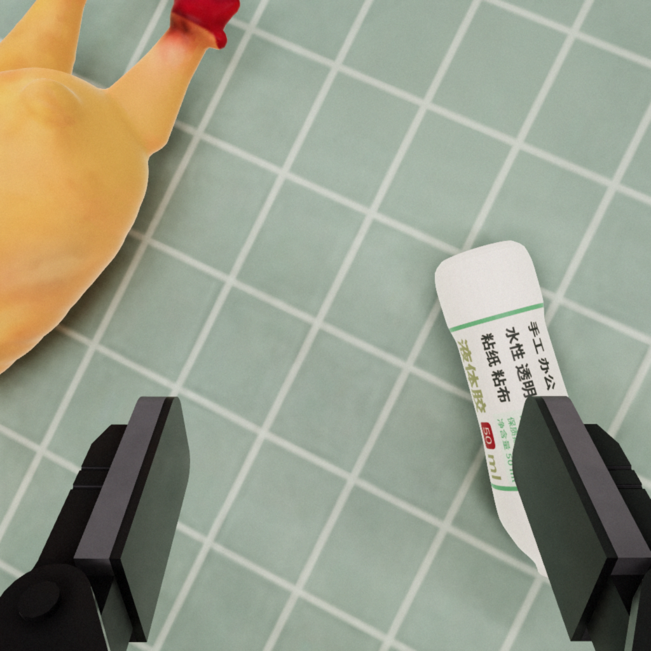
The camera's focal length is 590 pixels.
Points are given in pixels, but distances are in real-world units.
Q1. Distance from point (622, 480) to point (159, 554)?
A1. about 7.9cm

Q2. Say which is nearer to the lens: point (442, 302) or point (622, 480).
A2. point (622, 480)

Q3. What distance separates point (34, 139) from point (566, 509)?
A3. about 16.7cm

Q4. how far between point (145, 578) and point (104, 236)
A4. about 13.2cm

Q5. distance from camera to point (145, 578)?
A5. about 9.5cm

